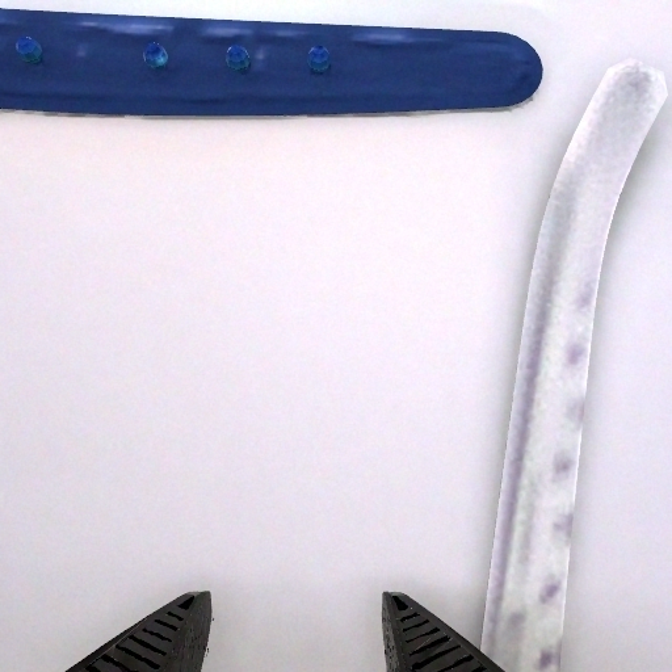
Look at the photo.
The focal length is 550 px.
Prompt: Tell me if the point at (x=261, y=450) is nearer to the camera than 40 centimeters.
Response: yes

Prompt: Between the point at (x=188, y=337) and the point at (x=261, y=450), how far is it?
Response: 4.6 centimeters

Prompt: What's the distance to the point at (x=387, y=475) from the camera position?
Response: 17.1 centimeters

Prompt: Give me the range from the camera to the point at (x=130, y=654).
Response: 10.7 centimeters

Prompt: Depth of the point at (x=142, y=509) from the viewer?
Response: 17.0 centimeters

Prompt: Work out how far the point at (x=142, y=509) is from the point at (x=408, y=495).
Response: 8.3 centimeters

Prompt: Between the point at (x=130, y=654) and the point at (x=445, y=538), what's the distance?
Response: 9.3 centimeters

